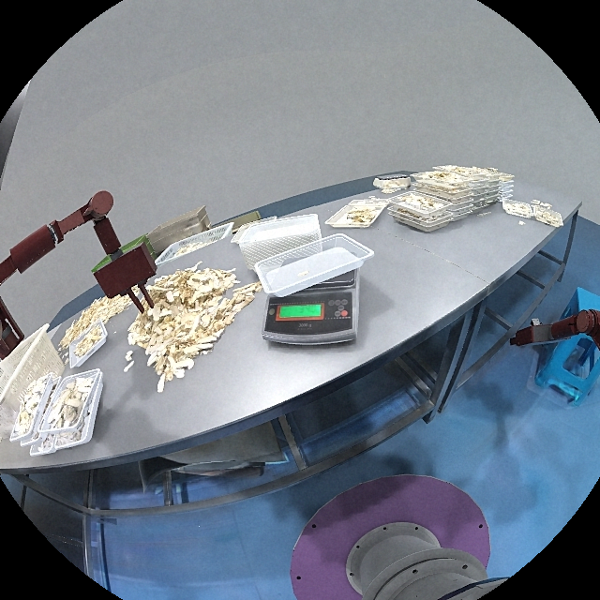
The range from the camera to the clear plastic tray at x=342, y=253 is 0.56 metres.
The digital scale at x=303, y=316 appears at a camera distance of 0.46 metres.
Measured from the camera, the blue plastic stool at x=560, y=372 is 0.64 metres away.
